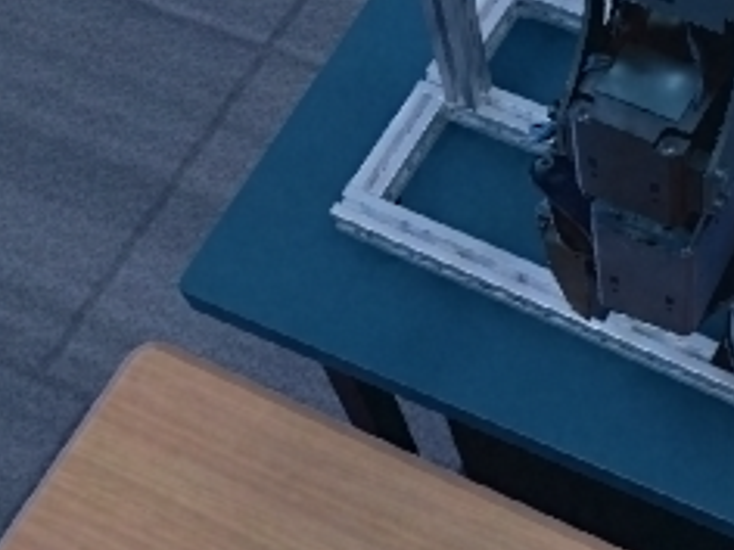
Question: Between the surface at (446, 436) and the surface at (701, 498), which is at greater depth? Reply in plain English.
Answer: From the camera's viewpoint, the farther of the surface at (446, 436) and the surface at (701, 498) is the surface at (446, 436).

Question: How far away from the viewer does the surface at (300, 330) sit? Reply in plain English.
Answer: The depth at the surface at (300, 330) is 765 mm.

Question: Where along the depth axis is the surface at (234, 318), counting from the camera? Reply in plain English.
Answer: The distance from the camera to the surface at (234, 318) is 785 mm.

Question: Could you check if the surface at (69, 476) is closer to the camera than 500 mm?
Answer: No.

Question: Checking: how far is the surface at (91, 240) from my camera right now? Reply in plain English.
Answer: The surface at (91, 240) sits 1729 mm from the camera.

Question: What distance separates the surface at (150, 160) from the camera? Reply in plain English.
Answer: Relative to the camera, the surface at (150, 160) sits at a depth of 1774 mm.

